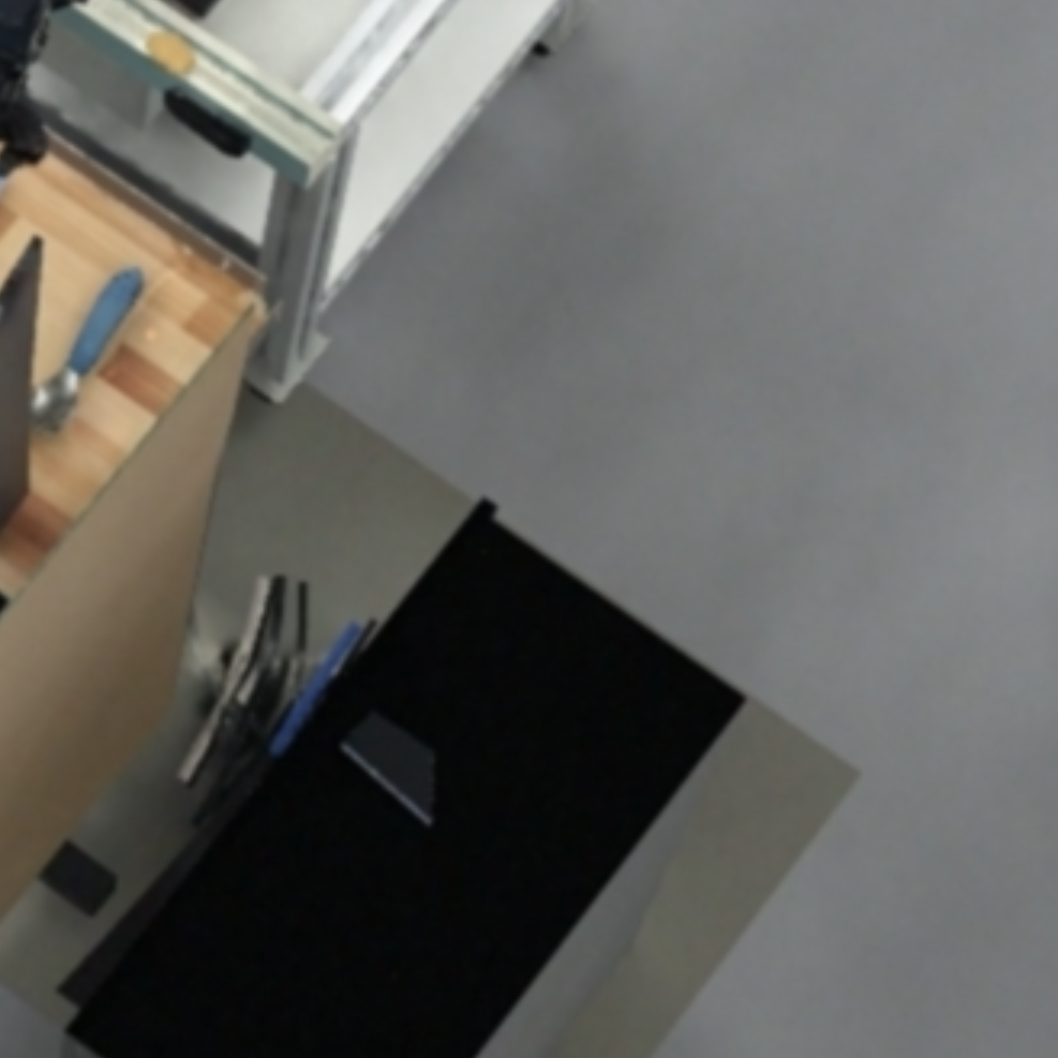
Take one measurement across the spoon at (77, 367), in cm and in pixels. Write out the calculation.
Physical size ≈ 12.7 cm
Opposite edges: (35, 430), (141, 272)
Size in the image = √((141 − 35)² + (430 − 272)²) = 190 px
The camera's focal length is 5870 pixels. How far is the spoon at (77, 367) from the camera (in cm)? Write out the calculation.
Distance from the camera = focal length × physical size / size in the image = 5870 × 12.7 / 190 = 392.4 cm
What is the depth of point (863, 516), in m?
4.268
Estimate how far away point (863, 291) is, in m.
4.336
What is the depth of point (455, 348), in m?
4.316
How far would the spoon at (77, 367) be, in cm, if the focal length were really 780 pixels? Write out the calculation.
Distance from the camera = focal length × physical size / size in the image = 780 × 12.7 / 190 = 52.1 cm
